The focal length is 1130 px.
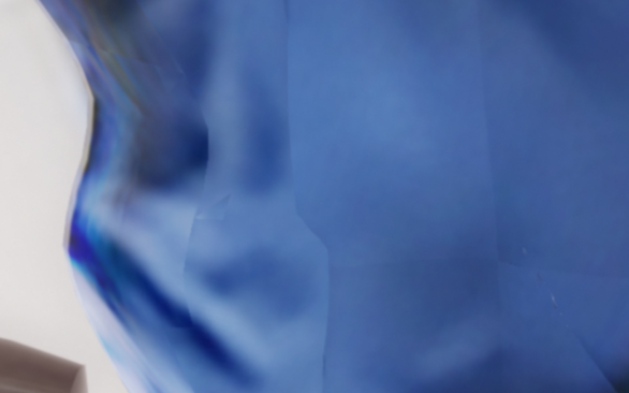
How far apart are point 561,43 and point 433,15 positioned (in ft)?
0.05

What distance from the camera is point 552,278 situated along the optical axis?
0.14 metres

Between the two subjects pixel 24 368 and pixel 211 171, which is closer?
pixel 211 171

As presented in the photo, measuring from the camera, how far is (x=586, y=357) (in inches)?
5.68

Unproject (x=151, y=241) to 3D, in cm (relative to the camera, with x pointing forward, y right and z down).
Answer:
(15.4, -2.2, 0.6)

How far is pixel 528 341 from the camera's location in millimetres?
150

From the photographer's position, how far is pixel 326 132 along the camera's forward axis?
0.14 metres

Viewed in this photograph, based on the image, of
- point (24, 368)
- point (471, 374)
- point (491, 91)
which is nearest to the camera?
point (491, 91)

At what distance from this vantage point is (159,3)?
5.62 inches

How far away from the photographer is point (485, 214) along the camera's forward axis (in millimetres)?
145

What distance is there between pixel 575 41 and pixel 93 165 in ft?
0.24

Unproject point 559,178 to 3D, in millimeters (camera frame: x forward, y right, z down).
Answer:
(139, 30, -2)

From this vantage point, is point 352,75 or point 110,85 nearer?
point 352,75

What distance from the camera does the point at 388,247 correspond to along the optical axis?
0.15 m

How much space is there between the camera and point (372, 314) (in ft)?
0.51

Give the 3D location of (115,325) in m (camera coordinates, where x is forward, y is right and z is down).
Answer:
(0.166, -0.029, 0.019)

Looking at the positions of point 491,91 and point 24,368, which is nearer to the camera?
point 491,91

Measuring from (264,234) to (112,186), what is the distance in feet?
0.08

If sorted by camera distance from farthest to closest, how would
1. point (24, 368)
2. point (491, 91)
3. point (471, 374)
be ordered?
point (24, 368)
point (471, 374)
point (491, 91)

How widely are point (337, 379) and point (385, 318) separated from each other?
0.042ft

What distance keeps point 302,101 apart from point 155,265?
3.1 centimetres

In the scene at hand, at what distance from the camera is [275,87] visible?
0.15 metres
